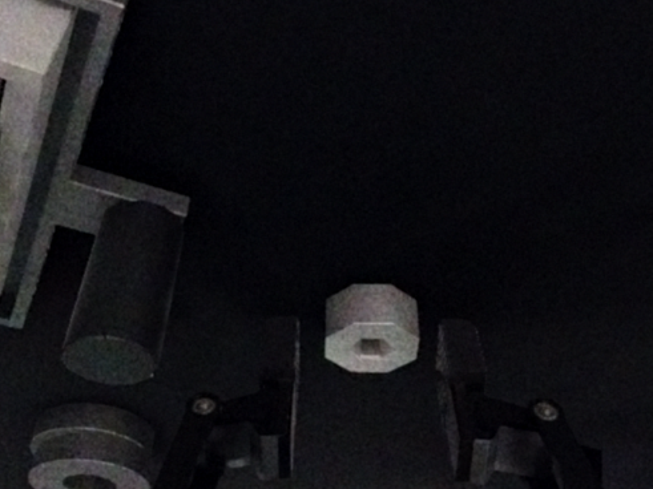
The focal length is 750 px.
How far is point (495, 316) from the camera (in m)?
0.189
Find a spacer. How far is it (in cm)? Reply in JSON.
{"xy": [385, 334], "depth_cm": 17.4}
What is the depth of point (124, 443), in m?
0.221
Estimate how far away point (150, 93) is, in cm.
13.9
